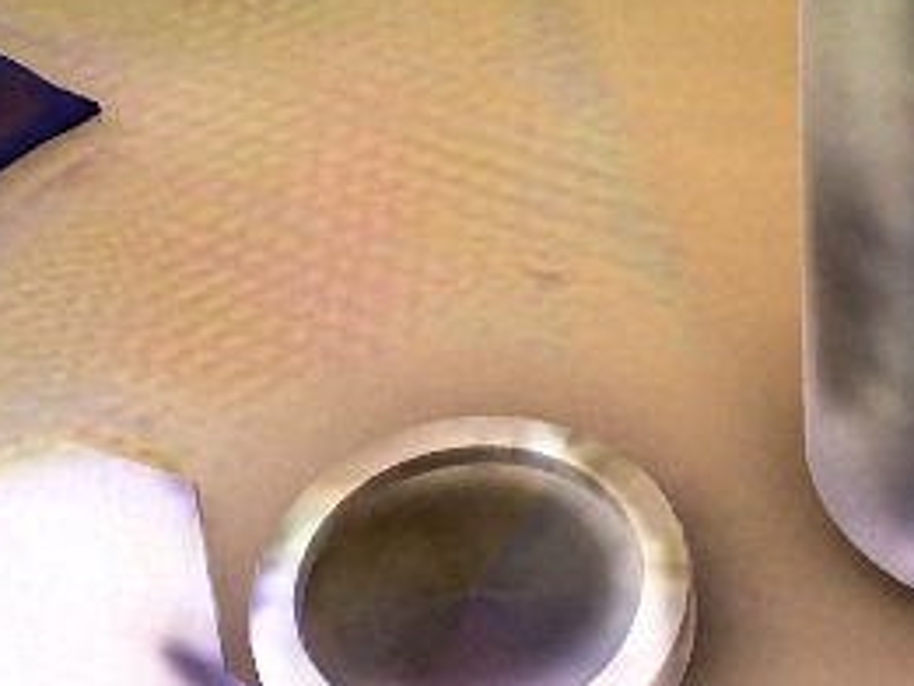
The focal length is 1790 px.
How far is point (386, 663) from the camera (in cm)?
20.7
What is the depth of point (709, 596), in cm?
21.7
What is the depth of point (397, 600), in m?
0.214
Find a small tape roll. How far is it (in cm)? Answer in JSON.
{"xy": [562, 621], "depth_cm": 20.9}
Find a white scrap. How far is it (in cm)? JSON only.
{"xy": [92, 561], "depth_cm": 23.0}
